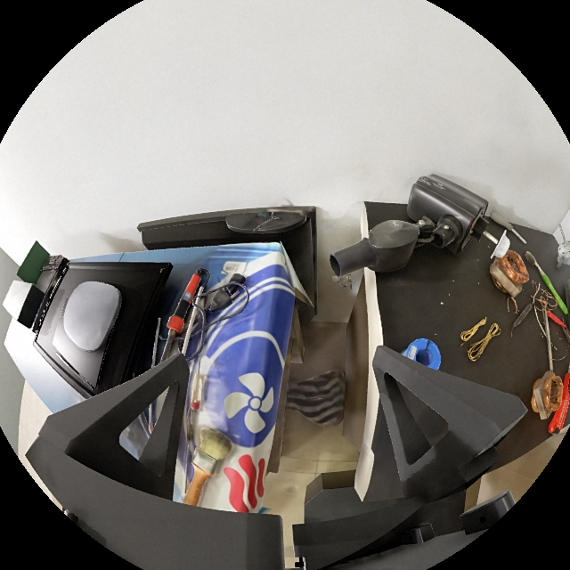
The copper stator at (511, 271) and the surface at (343, 346) differ in depth, and the closer of them is the copper stator at (511, 271).
The difference in camera distance, the surface at (159, 203) minus the surface at (293, 99), is 22.8 cm.
The estimated distance from the copper stator at (511, 271) to the orange handled paintbrush at (214, 448) is 55.6 cm.
Of the two, the orange handled paintbrush at (214, 448) and the surface at (294, 141), the one nearest the camera is the orange handled paintbrush at (214, 448).
In the comparison between the surface at (156, 230) and the surface at (318, 60), the closer to the camera is the surface at (318, 60).
The scene depth at the surface at (275, 379) is 34.3 cm.
